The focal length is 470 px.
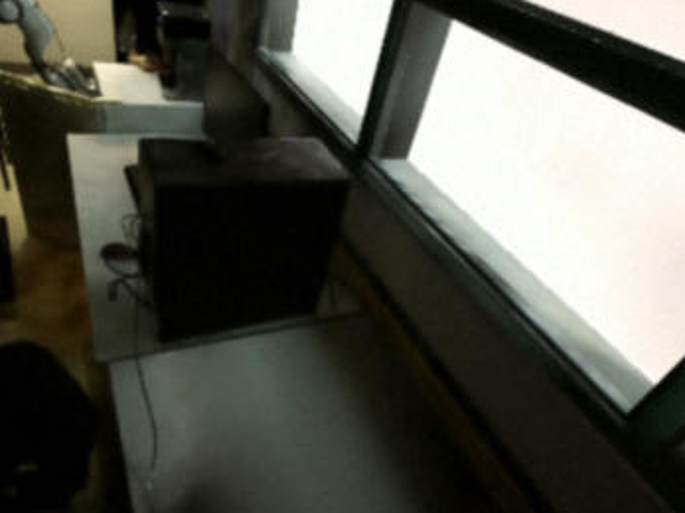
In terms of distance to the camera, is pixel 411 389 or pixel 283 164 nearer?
pixel 283 164

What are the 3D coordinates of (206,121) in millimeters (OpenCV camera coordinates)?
(-524, -520, 1835)

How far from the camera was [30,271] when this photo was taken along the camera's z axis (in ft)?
7.465

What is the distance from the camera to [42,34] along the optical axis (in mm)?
1882

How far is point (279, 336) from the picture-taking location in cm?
134.9

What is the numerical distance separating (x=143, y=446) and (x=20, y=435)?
0.750 ft

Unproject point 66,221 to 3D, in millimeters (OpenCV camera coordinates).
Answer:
(-1373, -169, 2361)

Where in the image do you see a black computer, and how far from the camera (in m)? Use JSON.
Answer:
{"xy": [233, 257], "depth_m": 1.171}

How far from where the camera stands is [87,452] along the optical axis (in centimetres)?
105.7

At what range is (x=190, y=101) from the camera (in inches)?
86.14

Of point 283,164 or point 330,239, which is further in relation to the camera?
point 330,239

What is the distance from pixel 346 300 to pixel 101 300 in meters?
0.724

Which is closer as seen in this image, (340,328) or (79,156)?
(340,328)

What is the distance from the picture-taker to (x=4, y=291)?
2017 mm

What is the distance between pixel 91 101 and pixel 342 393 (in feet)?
5.327

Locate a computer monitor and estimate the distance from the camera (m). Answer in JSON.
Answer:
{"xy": [231, 111], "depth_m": 1.578}

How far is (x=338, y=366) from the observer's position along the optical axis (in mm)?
1312

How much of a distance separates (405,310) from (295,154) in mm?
541

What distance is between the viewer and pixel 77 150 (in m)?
1.897
